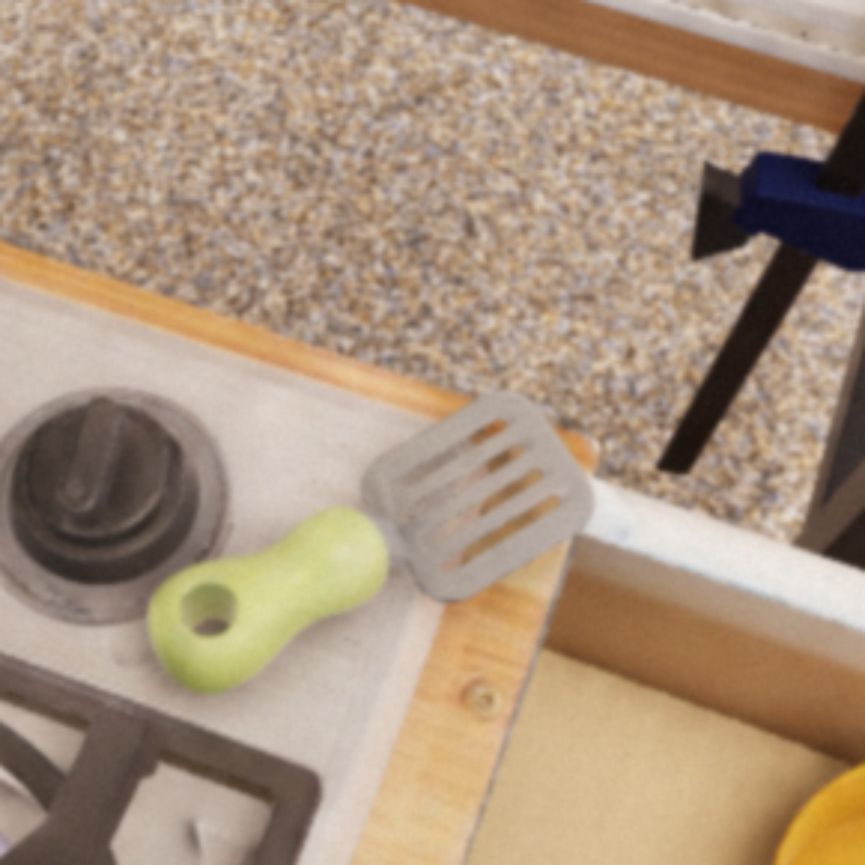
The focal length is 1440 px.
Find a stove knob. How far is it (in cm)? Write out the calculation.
Pixel: (79, 508)
Edges: (36, 562), (168, 429)
Size in pixels = √((168 − 36)² + (562 − 429)²) = 187 px
Actual size ≈ 3.5 cm
Depth = focal length × actual size / size in pixels = 1440 × 3.5 / 187 = 27.0 cm
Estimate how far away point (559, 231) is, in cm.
94.1
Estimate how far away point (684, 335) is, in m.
0.91
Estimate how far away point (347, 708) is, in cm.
26.4
